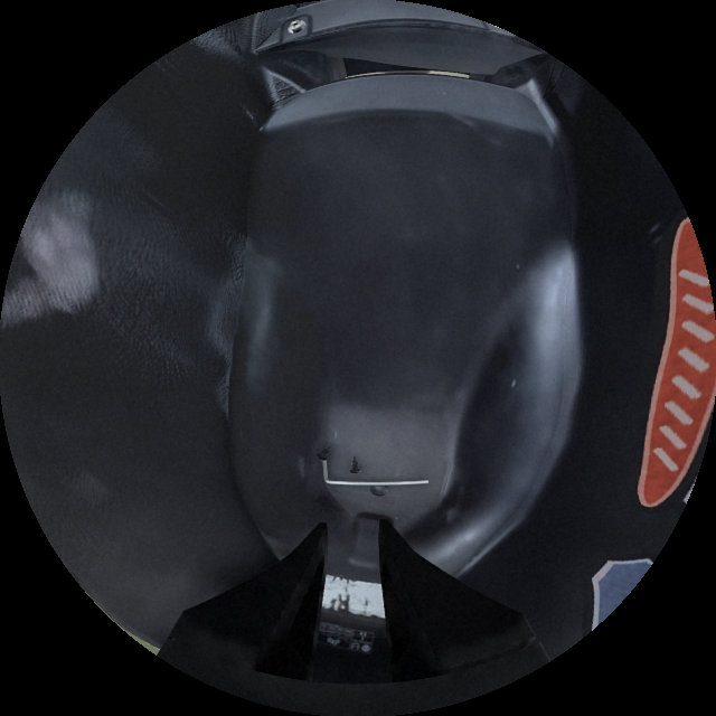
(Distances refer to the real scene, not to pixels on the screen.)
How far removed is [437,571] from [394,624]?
38 millimetres

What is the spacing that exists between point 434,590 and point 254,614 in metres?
0.04

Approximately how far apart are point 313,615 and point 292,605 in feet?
0.12

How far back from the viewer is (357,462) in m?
0.24

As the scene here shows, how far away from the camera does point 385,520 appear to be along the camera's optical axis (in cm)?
8.5

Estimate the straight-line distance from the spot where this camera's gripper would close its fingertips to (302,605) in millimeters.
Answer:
41

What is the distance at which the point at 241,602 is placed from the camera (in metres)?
0.03

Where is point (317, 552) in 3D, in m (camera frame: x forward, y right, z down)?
(0.065, -0.014, 0.066)

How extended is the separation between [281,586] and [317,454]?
0.22 meters

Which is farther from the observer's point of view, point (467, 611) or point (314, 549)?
point (314, 549)

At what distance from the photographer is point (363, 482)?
243 millimetres

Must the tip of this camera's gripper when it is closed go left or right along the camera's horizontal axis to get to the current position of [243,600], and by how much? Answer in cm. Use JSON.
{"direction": "left", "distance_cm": 2.3}

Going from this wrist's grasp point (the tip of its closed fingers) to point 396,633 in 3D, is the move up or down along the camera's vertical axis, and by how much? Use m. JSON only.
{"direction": "down", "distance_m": 0.017}

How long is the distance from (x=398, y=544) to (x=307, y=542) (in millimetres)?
31

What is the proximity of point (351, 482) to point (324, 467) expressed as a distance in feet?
0.11

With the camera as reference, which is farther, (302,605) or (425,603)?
(302,605)

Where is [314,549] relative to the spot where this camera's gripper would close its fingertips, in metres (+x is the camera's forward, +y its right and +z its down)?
(-0.027, -0.012, -0.013)

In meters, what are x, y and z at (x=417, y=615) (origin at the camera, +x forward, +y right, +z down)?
(0.028, 0.012, 0.050)

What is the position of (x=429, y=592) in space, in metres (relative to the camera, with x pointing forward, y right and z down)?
(0.036, 0.016, 0.052)

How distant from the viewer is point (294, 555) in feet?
0.19

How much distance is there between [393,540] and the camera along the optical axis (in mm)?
66

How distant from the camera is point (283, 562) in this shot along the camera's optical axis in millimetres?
53

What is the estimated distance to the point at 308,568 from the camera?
0.173 feet

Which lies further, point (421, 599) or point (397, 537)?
point (397, 537)

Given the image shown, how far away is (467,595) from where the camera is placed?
0.104ft
